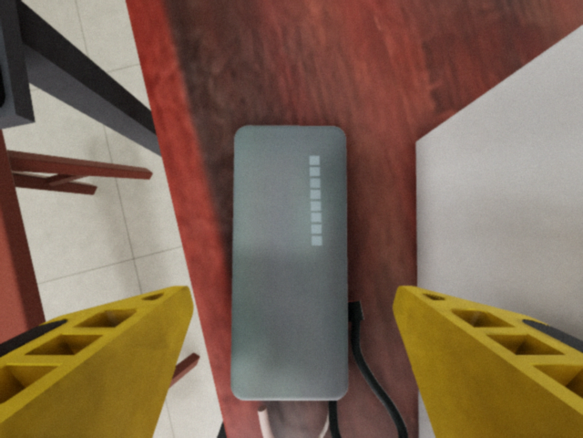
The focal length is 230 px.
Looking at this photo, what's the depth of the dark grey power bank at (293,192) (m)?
0.138 m.

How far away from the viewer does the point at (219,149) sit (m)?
0.163 m.

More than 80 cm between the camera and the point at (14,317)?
No.

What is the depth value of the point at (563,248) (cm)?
7.4 cm.

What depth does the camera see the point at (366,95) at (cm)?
16.5 cm.

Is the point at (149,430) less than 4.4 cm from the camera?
No.

